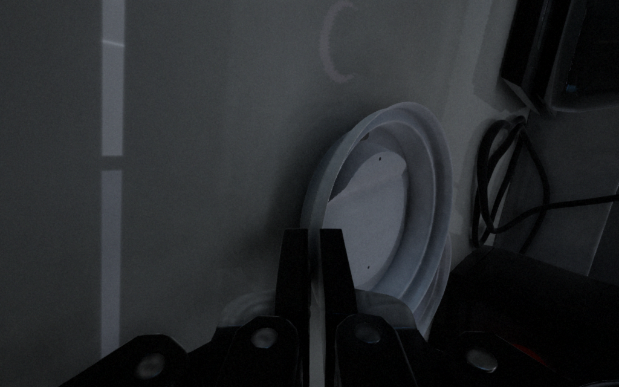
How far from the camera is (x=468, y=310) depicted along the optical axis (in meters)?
0.296

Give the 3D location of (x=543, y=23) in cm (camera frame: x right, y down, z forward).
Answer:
(18.2, -13.2, 27.2)

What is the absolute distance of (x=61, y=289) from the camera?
68mm

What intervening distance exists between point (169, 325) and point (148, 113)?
0.054 meters

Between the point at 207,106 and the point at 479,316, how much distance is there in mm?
291

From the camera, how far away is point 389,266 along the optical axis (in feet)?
0.558

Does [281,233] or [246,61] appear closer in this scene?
[246,61]

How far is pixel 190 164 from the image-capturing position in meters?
0.084

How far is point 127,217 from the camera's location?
0.246 feet

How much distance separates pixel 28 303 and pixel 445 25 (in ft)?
0.636

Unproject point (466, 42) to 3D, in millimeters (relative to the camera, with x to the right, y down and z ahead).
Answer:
(92, -88, 205)

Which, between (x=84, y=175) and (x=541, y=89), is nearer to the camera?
(x=84, y=175)

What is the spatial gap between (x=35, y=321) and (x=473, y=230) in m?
0.336

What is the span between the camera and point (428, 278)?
0.165 metres

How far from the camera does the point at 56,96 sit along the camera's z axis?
0.060 metres

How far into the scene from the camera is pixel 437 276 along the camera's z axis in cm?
23.7

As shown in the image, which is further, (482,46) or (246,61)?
(482,46)
